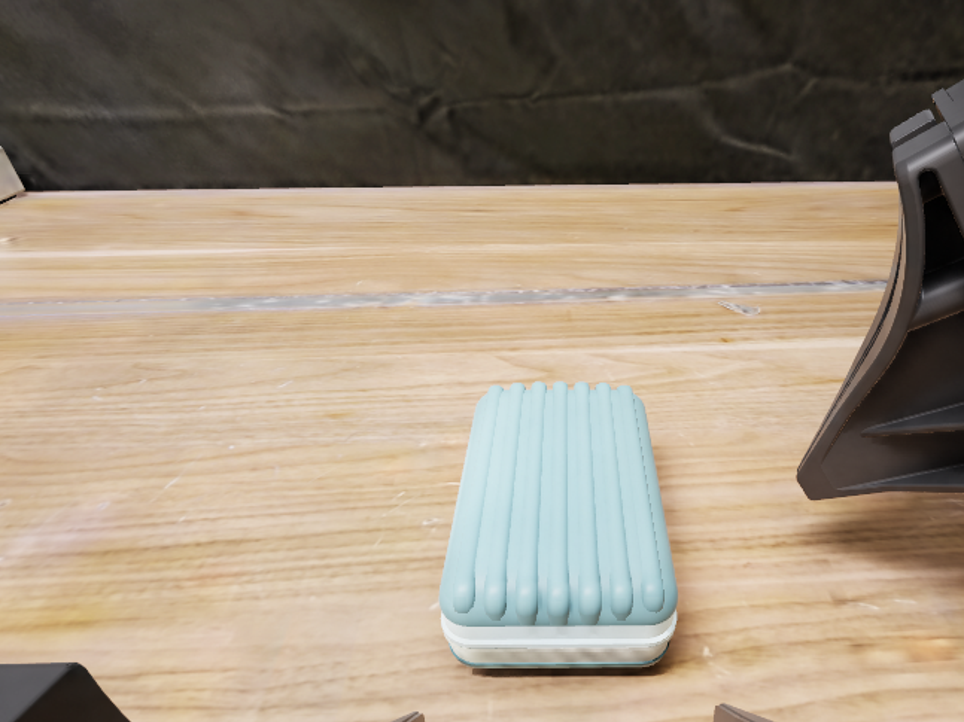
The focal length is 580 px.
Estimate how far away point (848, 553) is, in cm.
24.0
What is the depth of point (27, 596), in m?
0.223
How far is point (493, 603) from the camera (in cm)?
17.1
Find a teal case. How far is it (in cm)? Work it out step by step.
Location: (532, 487)
Endpoints: (453, 524), (665, 524)
Span in pixels = 665 - 453 = 212 px
True span ≈ 7.2 cm
Depth = focal length × true span / span in pixels = 580 × 7.2 / 212 = 19.7 cm
